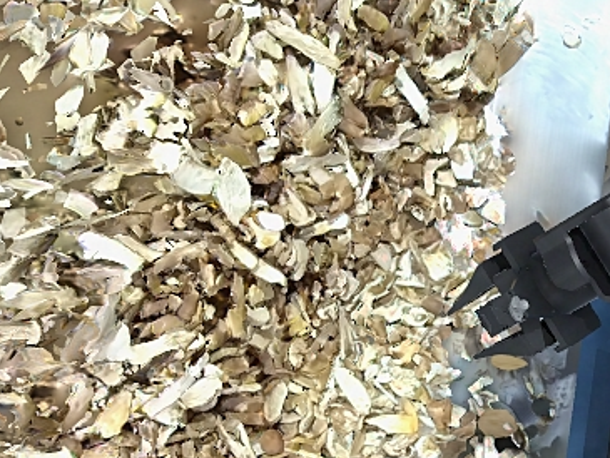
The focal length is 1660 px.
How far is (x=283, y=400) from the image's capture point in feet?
5.288

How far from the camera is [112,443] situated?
1514mm

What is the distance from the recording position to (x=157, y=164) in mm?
1394

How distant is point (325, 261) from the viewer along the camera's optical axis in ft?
5.066

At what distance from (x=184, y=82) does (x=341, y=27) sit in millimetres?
165

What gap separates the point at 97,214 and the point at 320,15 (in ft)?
0.894

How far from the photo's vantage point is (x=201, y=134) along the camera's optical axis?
1444 millimetres

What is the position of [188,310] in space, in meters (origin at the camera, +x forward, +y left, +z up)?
(1.485, 0.105, -0.073)

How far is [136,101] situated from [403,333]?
1.256 feet

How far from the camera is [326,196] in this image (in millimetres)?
1502

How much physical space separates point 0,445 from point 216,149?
13.73 inches

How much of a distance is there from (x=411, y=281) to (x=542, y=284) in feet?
0.968

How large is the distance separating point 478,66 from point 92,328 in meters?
0.460

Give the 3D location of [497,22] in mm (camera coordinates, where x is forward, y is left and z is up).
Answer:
(1625, -187, 201)

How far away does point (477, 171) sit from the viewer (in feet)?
5.343

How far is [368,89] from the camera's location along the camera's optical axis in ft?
4.939

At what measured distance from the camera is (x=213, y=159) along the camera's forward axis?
145.2 cm

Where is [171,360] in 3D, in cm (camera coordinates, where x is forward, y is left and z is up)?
(150.2, 12.1, -11.9)
